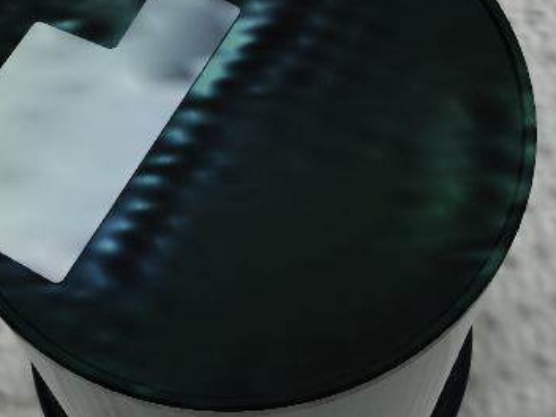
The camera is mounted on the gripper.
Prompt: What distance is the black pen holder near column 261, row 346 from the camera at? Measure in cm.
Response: 15.0 cm.

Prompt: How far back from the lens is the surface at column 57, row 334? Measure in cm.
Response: 15.0 cm.

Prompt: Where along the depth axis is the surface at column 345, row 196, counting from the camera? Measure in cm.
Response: 15.7 cm.

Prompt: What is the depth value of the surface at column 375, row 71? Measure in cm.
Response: 16.4 cm.

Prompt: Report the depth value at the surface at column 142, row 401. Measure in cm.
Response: 14.7 cm.

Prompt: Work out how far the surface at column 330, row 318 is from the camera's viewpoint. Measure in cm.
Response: 15.1 cm.

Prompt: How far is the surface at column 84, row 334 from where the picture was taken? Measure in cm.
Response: 15.0 cm.

